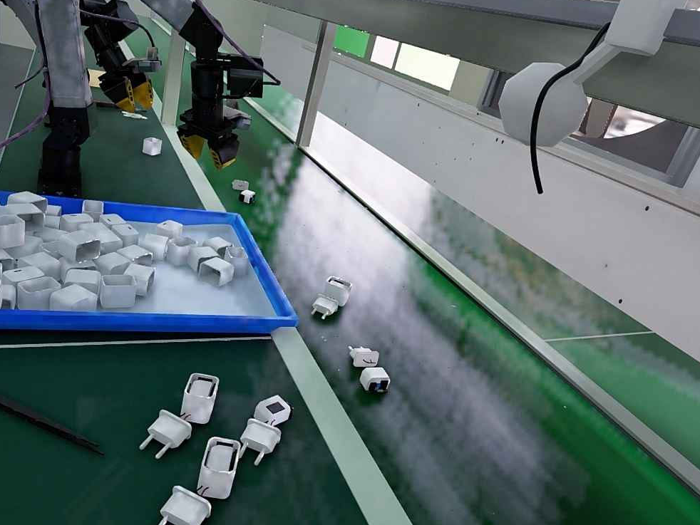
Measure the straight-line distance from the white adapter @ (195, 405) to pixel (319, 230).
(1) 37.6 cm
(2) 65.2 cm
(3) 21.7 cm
(2)
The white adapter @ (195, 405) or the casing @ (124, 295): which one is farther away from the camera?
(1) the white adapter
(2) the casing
(2)
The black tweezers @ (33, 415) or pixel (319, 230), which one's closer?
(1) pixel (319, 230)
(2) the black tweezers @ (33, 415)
(2)
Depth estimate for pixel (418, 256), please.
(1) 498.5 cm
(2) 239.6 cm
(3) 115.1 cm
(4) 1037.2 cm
(3)
